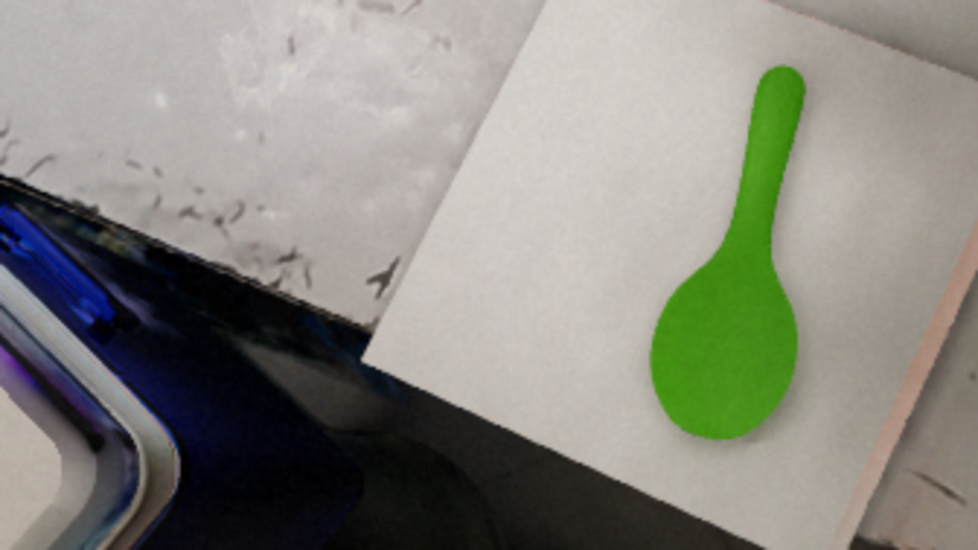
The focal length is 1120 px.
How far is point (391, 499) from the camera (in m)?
1.116
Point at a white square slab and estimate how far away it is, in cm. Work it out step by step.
Location: (644, 85)
Edges: (588, 465), (794, 13)
Size in pixels = √((794 − 588)² + (465 − 13)²) = 497 px
True size ≈ 27.2 cm
Distance = focal length × true size / size in pixels = 1120 × 27.2 / 497 = 61.3 cm
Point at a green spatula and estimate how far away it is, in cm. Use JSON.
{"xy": [717, 362], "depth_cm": 59.2}
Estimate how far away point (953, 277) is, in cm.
58.9
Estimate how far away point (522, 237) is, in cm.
61.7
